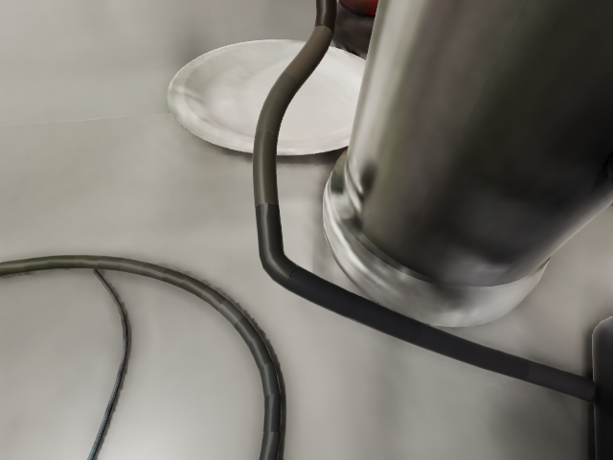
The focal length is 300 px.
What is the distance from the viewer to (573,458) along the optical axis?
0.494ft

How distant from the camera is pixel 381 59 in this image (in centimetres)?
13.0

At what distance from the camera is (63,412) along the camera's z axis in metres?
0.15

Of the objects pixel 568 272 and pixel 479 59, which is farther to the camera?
pixel 568 272

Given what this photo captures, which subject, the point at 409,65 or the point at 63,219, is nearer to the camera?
the point at 409,65

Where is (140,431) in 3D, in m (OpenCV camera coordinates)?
(-0.083, 0.100, 0.149)

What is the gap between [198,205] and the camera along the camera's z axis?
0.24 m

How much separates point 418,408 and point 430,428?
0.033ft

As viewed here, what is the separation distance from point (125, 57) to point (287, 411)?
0.44 meters

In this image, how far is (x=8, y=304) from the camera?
183 mm

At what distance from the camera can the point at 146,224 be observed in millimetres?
224

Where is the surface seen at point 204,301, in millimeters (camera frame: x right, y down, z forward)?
(-65, 46, 190)

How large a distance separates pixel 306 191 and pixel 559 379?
19.9 centimetres

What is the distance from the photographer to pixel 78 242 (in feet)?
0.69

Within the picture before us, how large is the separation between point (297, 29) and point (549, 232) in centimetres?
46.0

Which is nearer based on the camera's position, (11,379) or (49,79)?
(11,379)

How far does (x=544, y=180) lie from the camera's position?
4.28 inches
